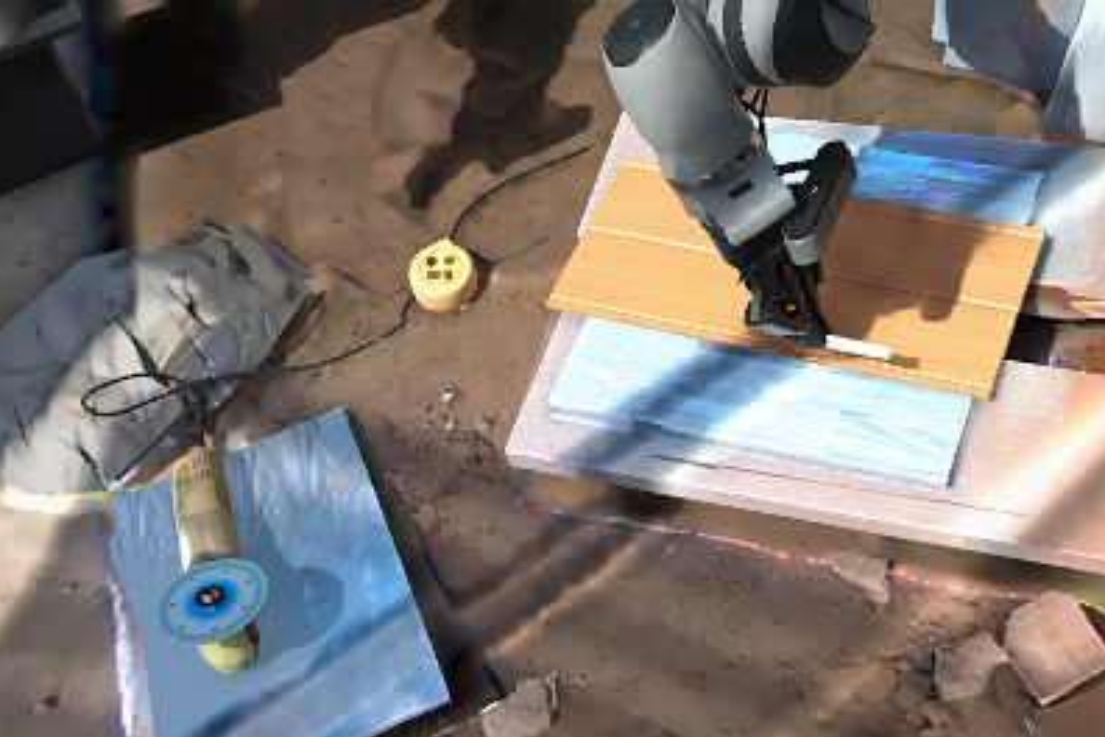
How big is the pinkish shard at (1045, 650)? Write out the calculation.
Physical span ≈ 7.3 cm
Edges: (1020, 667), (1088, 622)
Span in pixels = √((1088 − 1020)² + (667 − 622)²) = 82 px
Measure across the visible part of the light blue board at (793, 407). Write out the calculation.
Physical span ≈ 39.6 cm
Edges: (566, 360), (959, 442)
Span in pixels = √((959 − 566)² + (442 − 360)²) = 401 px
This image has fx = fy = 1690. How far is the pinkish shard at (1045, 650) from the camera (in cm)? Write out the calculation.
Distance = focal length × physical span / span in pixels = 1690 × 7.3 / 82 = 150.5 cm
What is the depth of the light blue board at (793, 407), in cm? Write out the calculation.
Distance = focal length × physical span / span in pixels = 1690 × 39.6 / 401 = 166.9 cm
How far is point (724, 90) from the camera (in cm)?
137.1
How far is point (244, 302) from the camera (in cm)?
181.7
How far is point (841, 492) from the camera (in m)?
1.559
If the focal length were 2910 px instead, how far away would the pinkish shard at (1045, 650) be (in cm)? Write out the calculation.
Distance = focal length × physical span / span in pixels = 2910 × 7.3 / 82 = 259.1 cm
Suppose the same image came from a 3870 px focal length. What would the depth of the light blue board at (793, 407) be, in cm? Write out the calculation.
Distance = focal length × physical span / span in pixels = 3870 × 39.6 / 401 = 382.2 cm
